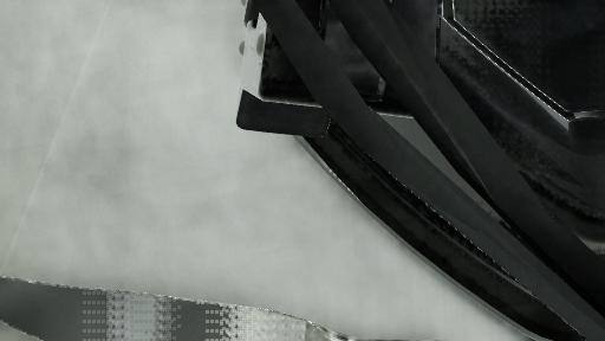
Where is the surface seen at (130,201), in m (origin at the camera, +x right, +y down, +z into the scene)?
(-0.052, 0.009, 0.375)

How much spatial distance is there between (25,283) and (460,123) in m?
0.221

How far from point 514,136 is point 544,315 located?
0.064m

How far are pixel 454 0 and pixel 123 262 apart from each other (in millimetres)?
124

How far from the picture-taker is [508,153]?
326mm

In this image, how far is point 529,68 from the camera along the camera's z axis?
0.334 meters

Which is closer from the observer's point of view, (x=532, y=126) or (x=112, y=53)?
(x=532, y=126)

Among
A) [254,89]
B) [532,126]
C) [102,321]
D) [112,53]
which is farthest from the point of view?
[112,53]

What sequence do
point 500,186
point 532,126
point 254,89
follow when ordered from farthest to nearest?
1. point 532,126
2. point 254,89
3. point 500,186

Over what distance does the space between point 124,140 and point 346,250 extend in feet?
0.247

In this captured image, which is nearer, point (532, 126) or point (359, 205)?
point (532, 126)

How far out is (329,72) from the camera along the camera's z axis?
17.5 cm

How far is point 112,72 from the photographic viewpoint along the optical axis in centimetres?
38.5

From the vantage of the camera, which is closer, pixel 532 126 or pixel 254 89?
pixel 254 89

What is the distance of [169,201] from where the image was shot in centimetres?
37.5

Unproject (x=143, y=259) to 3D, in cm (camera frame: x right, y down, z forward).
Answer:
(-4.7, 2.7, 37.1)

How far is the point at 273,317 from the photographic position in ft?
1.187

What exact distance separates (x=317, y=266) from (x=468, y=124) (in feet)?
0.665

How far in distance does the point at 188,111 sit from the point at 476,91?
9.7 cm

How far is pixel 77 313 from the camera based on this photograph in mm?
363

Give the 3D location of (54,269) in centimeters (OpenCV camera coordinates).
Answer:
(-7.3, 2.9, 36.9)

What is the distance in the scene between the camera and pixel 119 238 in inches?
14.64

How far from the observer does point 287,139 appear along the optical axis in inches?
14.99
